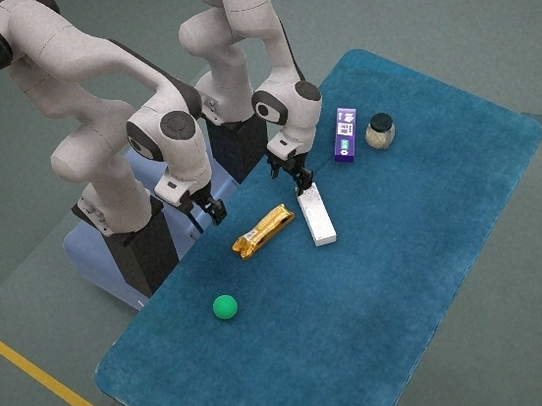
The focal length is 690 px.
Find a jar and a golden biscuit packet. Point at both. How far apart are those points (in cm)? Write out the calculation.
Jar: pixel (379, 139), depth ≈ 211.3 cm
Golden biscuit packet: pixel (269, 228), depth ≈ 197.9 cm
Gap in the image plane ≈ 42.6 cm
Depth gap = 211.3 - 197.9 = 13.4 cm
Distance = sqrt(gap in the image plane^2 + depth gap^2) = sqrt(42.6^2 + 13.4^2) = 44.7 cm
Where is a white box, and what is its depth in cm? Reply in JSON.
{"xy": [313, 220], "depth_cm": 198.7}
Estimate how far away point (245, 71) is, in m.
2.069
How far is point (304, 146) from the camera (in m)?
1.813
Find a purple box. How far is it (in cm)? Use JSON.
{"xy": [345, 154], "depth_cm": 210.9}
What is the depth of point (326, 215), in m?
1.996
